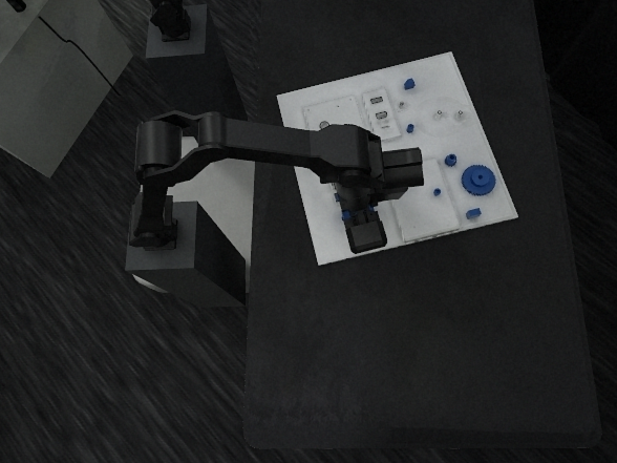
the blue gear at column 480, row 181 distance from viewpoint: 89.3 cm.
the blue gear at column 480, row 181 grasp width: 6.2 cm.
